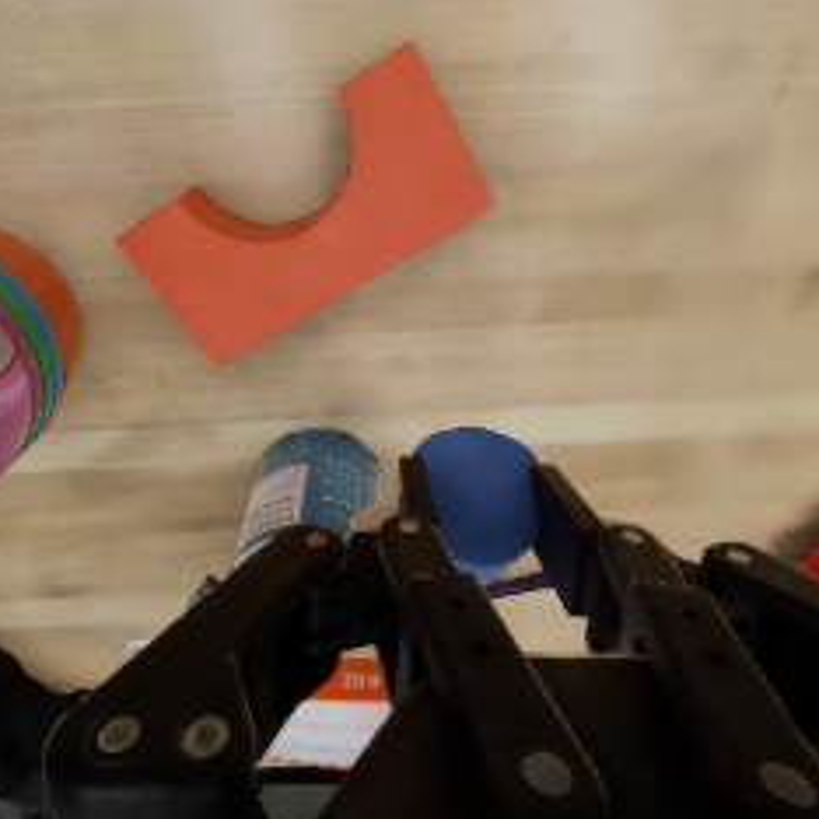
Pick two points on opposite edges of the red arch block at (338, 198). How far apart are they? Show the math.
Physical span ≈ 14.9 cm
Edges: (171, 310), (454, 121)
Apparent span = sqrt((454 - 171)^2 + (310 - 121)^2) = 340 px
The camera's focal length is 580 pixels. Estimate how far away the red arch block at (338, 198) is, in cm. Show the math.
Distance from the camera = focal length * physical span / apparent span = 580 * 14.9 / 340 = 25.4 cm
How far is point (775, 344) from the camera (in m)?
0.317
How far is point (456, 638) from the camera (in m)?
0.078
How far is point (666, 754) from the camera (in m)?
0.070
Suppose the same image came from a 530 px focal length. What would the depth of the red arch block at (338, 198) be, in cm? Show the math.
Distance from the camera = focal length * physical span / apparent span = 530 * 14.9 / 340 = 23.2 cm
